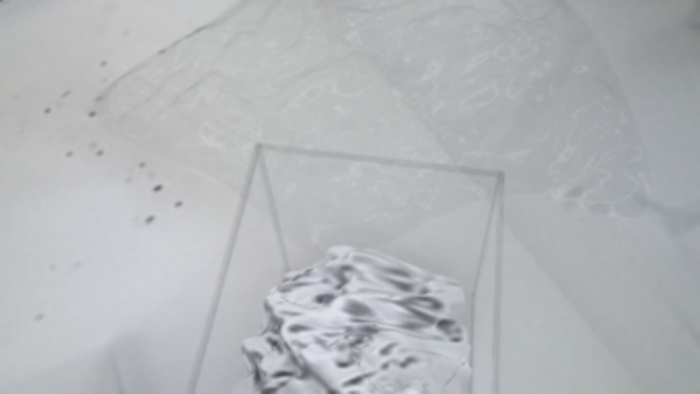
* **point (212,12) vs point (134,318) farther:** point (212,12)
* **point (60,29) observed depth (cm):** 28.0
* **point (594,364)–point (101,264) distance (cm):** 13.8
